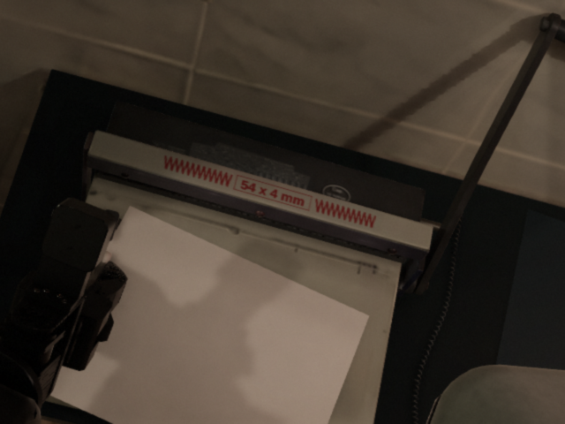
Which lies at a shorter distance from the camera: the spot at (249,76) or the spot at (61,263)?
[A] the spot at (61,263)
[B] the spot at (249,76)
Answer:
A
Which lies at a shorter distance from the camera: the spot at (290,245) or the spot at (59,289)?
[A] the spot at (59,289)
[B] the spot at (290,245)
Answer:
A
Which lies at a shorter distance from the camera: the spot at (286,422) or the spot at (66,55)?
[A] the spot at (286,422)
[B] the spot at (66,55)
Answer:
A
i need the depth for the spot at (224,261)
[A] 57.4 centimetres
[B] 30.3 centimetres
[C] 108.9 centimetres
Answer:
C
